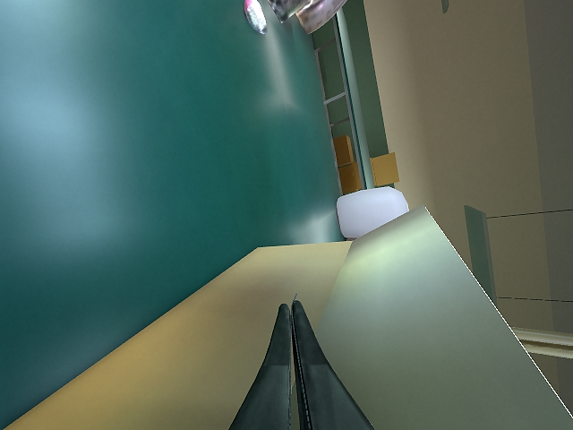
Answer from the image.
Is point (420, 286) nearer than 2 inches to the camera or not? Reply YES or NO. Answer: NO
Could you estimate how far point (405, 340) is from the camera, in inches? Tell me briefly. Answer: 3.8 inches from the camera.
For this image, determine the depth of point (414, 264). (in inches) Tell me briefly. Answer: Around 5.9 inches.
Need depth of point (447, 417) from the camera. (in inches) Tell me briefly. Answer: Somewhere near 2.5 inches.
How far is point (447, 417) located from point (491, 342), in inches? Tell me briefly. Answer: Straight line: 1.3 inches.
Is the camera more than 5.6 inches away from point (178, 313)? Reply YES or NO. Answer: YES
